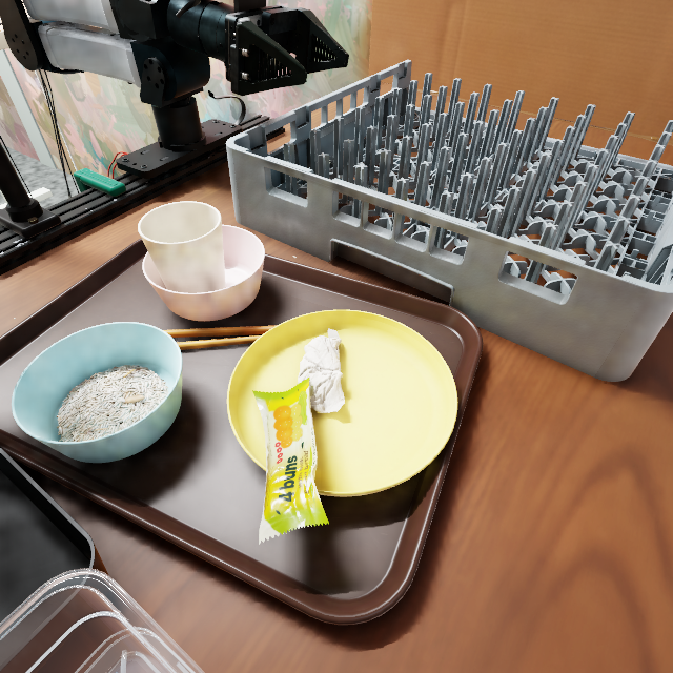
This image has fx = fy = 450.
From where the picture was taken, the grey dishwasher rack located at (632, 313) is about 357 millimetres away.
Measured from the camera, the white cup located at (175, 245) is 391 millimetres away.
Going straight from the grey dishwasher rack located at (632, 313) to the crumpled white tissue located at (327, 382) covers 251 millimetres.
In terms of distance to the camera, between point (555, 52) and the crumpled white tissue located at (327, 382) the larger belongs to point (555, 52).
The light blue bowl located at (89, 357) sits 382 millimetres from the camera.
The range from the camera to point (537, 459) is 350 millimetres.
Of point (385, 503) and point (519, 151), the one sitting further away is point (519, 151).
